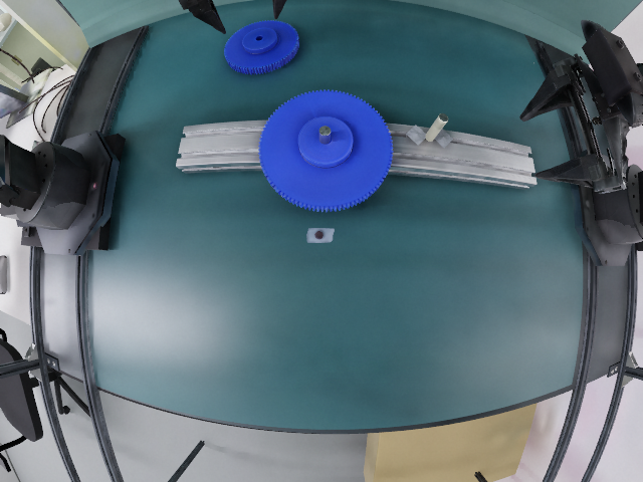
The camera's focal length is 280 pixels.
Question: How far away from the viewer does the silver aluminium rail at (x=472, y=155) sit?
Answer: 31.5 centimeters

Question: From the camera, how far is point (x=215, y=290)?
Answer: 33.2 centimeters

Question: Can you estimate how far the large blue gear at (x=288, y=154) is from the silver aluminium rail at (x=472, y=155)?
Answer: 23.5 centimeters

Question: Can you measure point (x=406, y=479) to point (x=31, y=288)?
Answer: 125.3 centimeters

Question: please estimate depth for point (x=320, y=214)
Answer: 34.0 centimeters

Question: Looking at this photo, what's the depth of point (x=31, y=288)?
Answer: 31.7 centimeters

Question: Does the camera see the large blue gear at (x=288, y=154) from a shorter distance than point (x=325, y=25)? Reply YES or NO.
Answer: YES

Question: Need depth of point (x=406, y=479) from the camera.
Answer: 73.4 centimeters

